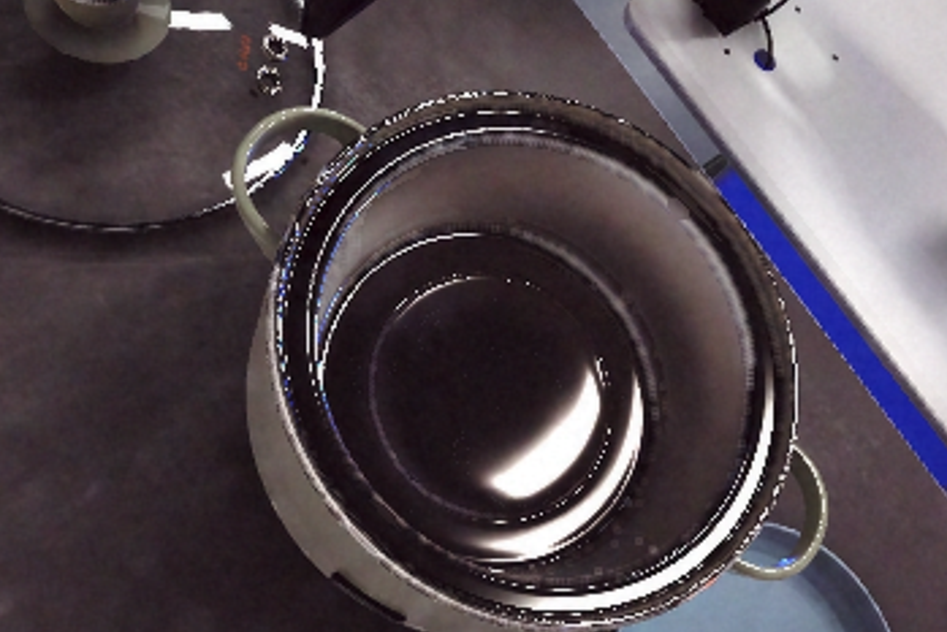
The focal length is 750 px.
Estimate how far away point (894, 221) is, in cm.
58.2
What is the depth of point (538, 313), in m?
0.414
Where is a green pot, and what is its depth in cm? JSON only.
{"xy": [622, 432], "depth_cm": 41.4}
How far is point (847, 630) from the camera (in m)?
0.468
